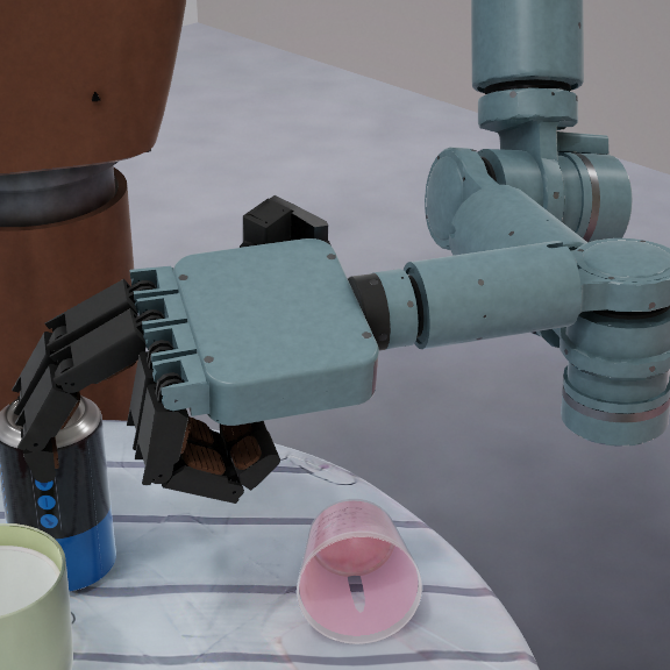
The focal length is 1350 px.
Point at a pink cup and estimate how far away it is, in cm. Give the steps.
Position in the image: (322, 572)
Edge pixels: (347, 643), (378, 506)
Span in the image = √((378 − 347)² + (643 − 506)²) = 140 px
True span ≈ 8.5 cm
Distance = focal length × true span / span in the image = 1350 × 8.5 / 140 = 82.0 cm
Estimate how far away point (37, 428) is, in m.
0.721
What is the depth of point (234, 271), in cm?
72.4
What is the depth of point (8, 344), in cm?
106.9
